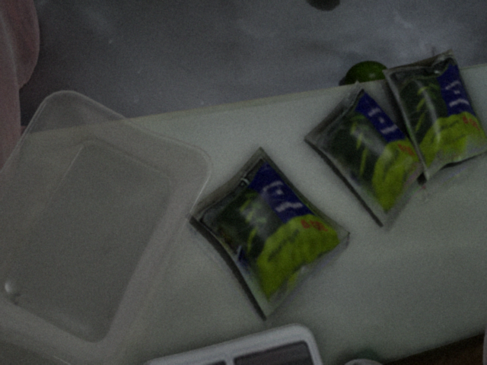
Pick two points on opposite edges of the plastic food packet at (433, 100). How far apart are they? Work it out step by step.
Real size ≈ 11.9 cm
Edges: (418, 61), (458, 161)
Apparent size = √((458 − 418)² + (161 − 61)²) = 108 px
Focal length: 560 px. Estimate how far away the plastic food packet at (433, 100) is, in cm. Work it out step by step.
Distance = focal length × real size / apparent size = 560 × 11.9 / 108 = 61.7 cm
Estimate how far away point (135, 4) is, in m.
0.69
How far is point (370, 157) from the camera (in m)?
0.56
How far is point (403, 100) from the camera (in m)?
0.59
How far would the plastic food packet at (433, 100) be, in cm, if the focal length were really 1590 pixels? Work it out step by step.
Distance = focal length × real size / apparent size = 1590 × 11.9 / 108 = 175.2 cm
